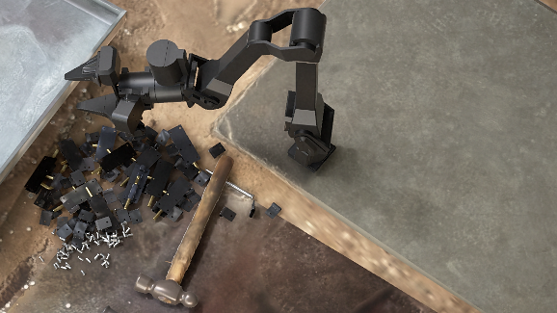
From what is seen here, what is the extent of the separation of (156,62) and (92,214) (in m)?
0.323

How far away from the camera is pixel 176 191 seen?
14.307 ft

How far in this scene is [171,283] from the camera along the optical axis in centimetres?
424.3

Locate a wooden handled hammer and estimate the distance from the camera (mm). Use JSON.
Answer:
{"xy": [159, 289], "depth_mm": 4235}

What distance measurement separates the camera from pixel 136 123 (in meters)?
4.262

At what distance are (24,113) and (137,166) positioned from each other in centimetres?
23.1

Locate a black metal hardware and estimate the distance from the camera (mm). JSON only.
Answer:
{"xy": [115, 158], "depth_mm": 4374}

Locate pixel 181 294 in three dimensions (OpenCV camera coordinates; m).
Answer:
(-0.167, 0.238, 4.239)

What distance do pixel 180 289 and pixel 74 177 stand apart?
0.291m

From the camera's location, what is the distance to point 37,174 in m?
4.353

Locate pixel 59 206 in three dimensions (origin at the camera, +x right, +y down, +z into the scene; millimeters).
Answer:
(-386, 88, 4324)

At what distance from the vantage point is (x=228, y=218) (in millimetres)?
4350

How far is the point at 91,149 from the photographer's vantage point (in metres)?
4.394

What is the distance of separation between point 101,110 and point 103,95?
0.101ft

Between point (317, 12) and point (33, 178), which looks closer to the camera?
point (317, 12)

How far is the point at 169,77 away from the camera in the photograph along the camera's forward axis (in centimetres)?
420.3

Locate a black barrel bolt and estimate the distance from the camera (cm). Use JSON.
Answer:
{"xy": [158, 185], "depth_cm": 436.6}

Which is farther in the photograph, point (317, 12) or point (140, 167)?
point (140, 167)

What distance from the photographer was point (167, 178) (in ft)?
14.359

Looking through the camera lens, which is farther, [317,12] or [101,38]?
[101,38]
